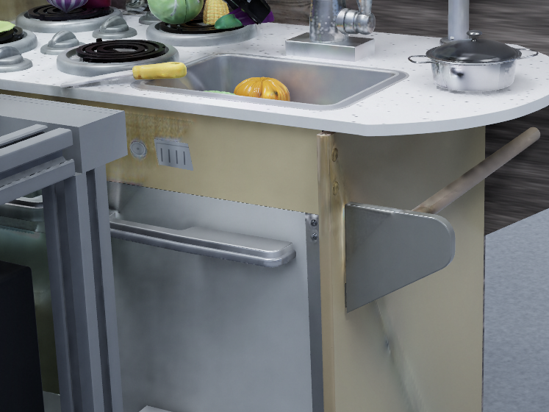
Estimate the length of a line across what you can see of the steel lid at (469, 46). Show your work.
Actual size ≈ 7.4 cm
Opposite edges: (438, 46), (510, 46)
Apparent size = 510 - 438 = 72 px
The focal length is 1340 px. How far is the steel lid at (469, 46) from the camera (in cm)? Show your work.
Depth = focal length * actual size / apparent size = 1340 * 7.4 / 72 = 137.7 cm
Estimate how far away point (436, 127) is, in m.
1.26
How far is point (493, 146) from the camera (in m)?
1.63
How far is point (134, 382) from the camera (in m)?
1.49
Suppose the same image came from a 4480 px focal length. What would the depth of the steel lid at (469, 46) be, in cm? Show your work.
Depth = focal length * actual size / apparent size = 4480 * 7.4 / 72 = 460.4 cm
